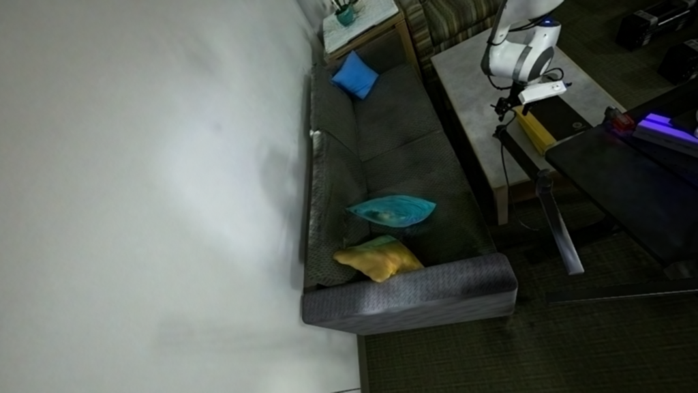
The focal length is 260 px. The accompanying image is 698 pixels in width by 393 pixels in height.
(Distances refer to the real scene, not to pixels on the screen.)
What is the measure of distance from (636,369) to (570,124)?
96.5 centimetres

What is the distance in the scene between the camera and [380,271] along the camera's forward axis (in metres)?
0.88

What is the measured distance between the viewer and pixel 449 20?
1.88 metres

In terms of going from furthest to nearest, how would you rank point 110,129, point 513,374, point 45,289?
point 513,374 → point 110,129 → point 45,289

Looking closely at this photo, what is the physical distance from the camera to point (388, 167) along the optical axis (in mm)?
1502

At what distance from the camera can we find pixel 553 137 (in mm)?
1014

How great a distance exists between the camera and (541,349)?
1119mm

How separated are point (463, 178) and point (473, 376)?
91.7cm

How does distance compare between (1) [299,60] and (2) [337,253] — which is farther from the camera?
(1) [299,60]

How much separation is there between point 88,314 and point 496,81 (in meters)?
1.79

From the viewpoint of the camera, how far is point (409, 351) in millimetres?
1346

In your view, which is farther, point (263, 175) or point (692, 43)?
point (692, 43)

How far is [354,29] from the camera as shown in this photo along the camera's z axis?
6.424 feet

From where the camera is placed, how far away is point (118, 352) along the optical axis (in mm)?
516

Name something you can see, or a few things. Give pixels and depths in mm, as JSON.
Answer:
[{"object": "teal pillow", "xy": [397, 207], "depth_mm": 1028}, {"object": "yellow pillow", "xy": [382, 266], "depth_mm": 914}, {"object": "blue pillow", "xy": [360, 83], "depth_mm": 1836}]

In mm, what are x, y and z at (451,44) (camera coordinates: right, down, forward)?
(808, -1200, 2019)

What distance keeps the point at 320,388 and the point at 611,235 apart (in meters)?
1.42

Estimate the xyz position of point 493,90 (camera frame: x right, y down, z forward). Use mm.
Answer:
(770, -566, 1369)
